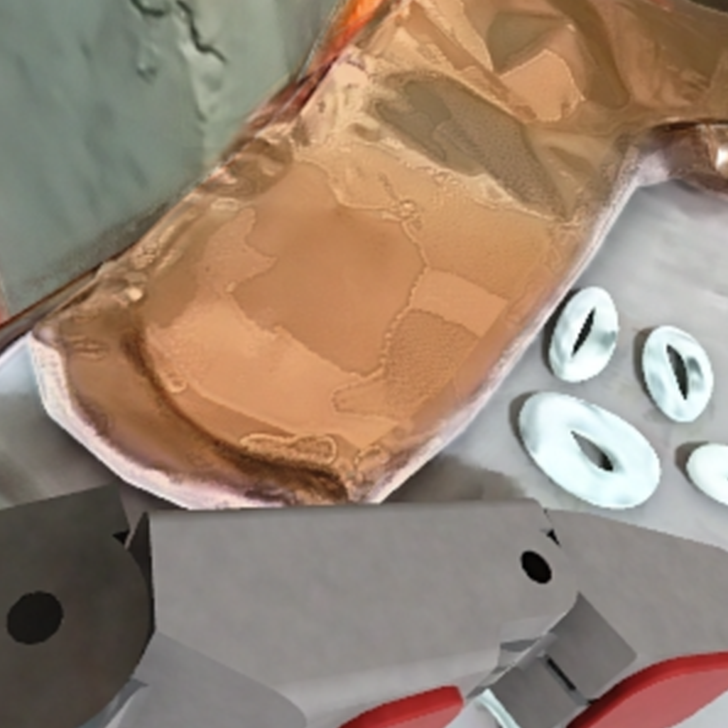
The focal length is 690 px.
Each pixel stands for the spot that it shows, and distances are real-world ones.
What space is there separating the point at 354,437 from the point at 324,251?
3.57 inches

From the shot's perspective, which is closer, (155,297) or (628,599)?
(628,599)

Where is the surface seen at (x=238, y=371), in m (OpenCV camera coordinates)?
(-0.041, 0.000, 0.239)

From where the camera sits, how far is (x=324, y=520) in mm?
115

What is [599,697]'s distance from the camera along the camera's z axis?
13.6 centimetres

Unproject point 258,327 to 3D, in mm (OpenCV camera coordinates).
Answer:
(-37, -16, 253)

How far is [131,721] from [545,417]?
161 mm

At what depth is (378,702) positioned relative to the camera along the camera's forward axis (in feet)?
0.34

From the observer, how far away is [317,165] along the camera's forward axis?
0.31 meters

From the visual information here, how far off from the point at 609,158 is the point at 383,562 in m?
0.28

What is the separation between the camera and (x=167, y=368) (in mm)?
239

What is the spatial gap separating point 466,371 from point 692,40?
283 millimetres

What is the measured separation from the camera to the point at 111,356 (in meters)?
0.24

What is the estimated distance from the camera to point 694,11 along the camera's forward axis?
0.43m

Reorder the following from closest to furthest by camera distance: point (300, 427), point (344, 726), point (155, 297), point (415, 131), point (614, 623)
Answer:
1. point (344, 726)
2. point (614, 623)
3. point (300, 427)
4. point (155, 297)
5. point (415, 131)

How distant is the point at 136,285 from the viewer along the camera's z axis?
25.6 cm

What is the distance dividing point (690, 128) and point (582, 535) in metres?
0.28

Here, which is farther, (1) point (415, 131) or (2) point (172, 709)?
(1) point (415, 131)

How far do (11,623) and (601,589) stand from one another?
0.307 ft

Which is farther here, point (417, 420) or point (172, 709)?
point (417, 420)

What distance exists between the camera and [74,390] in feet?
0.75

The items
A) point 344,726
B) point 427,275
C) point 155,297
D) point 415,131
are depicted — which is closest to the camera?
point 344,726

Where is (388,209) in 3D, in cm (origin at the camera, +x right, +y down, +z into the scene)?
(1.1, -7.0, 29.7)
